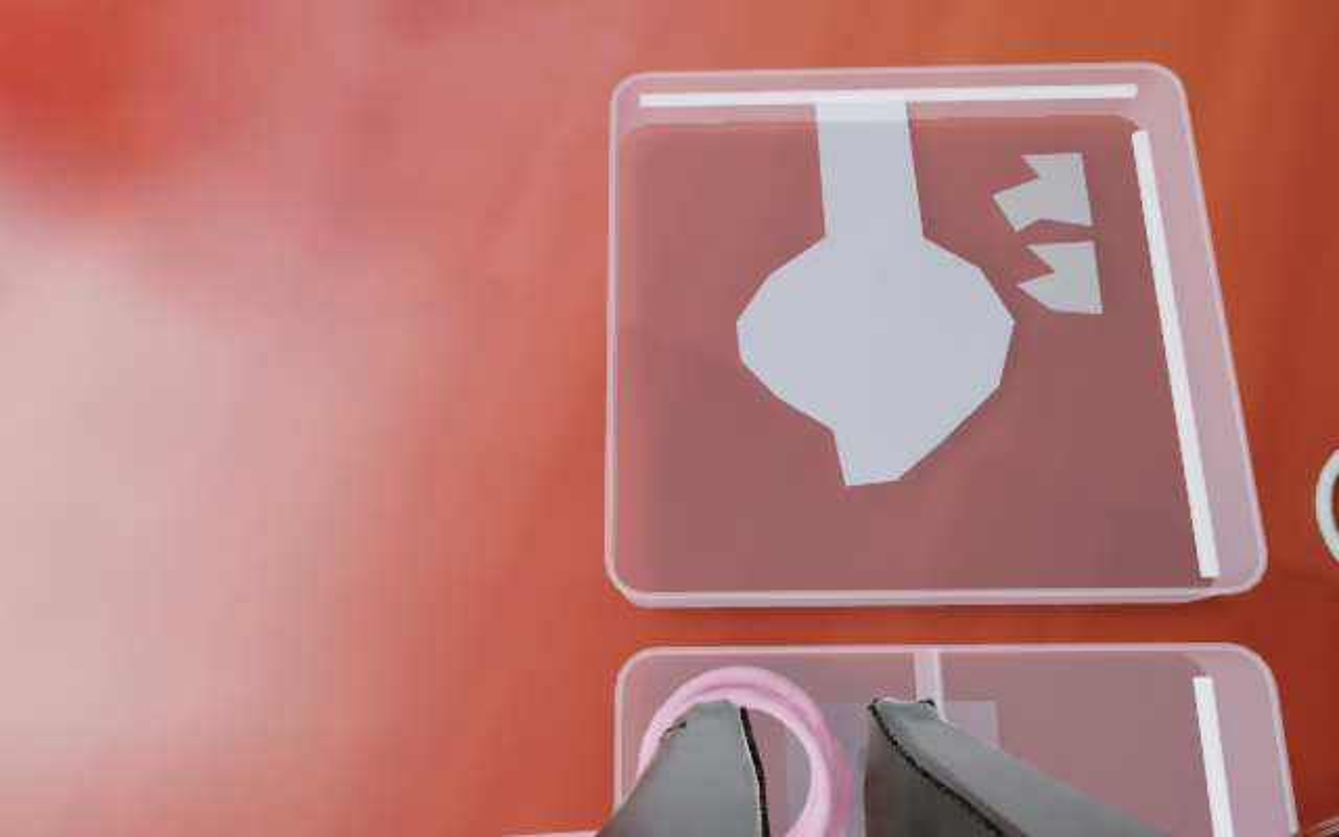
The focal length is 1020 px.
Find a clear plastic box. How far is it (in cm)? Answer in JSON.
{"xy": [1024, 423], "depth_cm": 12.2}
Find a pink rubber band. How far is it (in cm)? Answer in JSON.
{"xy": [831, 750], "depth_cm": 10.7}
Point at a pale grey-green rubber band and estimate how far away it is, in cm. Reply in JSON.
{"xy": [1325, 522], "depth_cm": 12.0}
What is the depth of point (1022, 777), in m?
0.059
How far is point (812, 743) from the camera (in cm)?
10.6
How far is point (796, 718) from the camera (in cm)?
10.6
